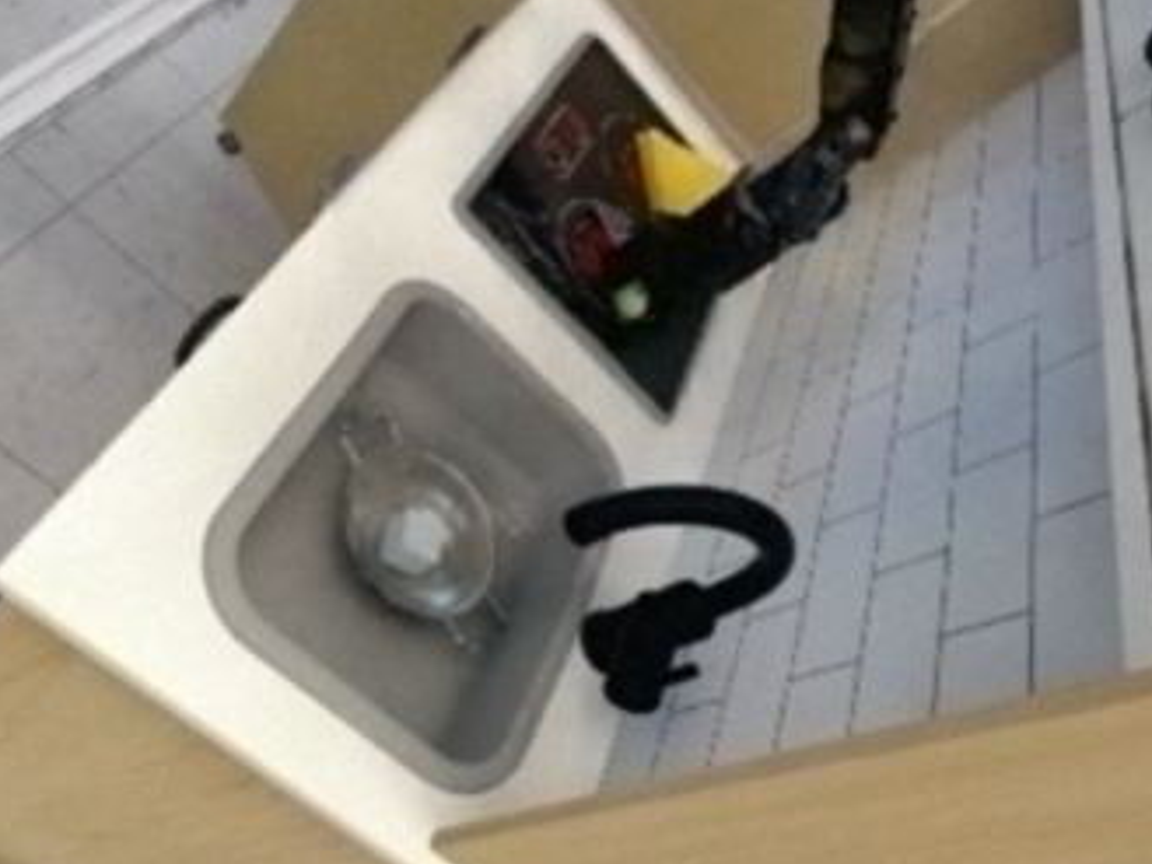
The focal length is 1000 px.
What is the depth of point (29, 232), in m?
1.14
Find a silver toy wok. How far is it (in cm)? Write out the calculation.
Pixel: (467, 508)
Edges: (347, 534), (493, 522)
Apparent span = sqrt((493 - 347)^2 + (534 - 522)^2) = 146 px
Real span: about 8.4 cm
Distance = focal length * real span / apparent span = 1000 * 8.4 / 146 = 57.5 cm
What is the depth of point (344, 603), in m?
0.52
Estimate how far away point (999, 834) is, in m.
0.28
